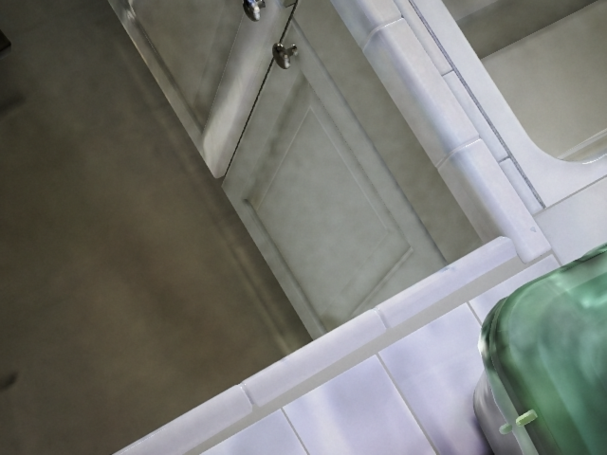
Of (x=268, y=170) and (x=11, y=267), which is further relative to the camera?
(x=11, y=267)

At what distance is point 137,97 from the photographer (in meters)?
2.383

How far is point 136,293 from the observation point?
7.444ft

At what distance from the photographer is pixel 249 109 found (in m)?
1.996

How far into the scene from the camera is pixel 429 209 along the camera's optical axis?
1592 mm

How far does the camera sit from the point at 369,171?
5.550 ft

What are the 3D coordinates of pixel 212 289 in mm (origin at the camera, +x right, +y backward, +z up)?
(-152, -2297, -104)

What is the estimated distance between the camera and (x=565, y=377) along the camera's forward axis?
3.697ft

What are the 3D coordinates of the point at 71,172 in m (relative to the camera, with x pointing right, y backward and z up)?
(-0.393, -2.315, 0.092)

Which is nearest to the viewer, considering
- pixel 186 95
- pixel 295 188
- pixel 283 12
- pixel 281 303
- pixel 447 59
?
pixel 447 59

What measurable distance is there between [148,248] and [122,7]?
403mm

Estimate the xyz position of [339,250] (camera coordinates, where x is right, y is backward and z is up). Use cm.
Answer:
(5.0, -190.2, -3.2)

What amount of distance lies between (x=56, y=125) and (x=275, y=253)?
0.473 meters

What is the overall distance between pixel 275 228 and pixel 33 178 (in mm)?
467

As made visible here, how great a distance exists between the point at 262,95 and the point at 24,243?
0.587m

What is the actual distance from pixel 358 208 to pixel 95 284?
2.130 ft

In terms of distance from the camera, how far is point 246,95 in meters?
1.939

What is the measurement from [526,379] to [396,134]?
50.5cm

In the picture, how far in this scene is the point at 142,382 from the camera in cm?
222.3

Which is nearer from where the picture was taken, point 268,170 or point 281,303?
point 268,170

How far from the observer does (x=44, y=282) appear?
88.39 inches

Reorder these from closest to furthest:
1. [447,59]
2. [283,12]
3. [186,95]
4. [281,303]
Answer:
[447,59]
[283,12]
[186,95]
[281,303]

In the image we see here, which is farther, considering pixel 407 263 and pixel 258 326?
pixel 258 326
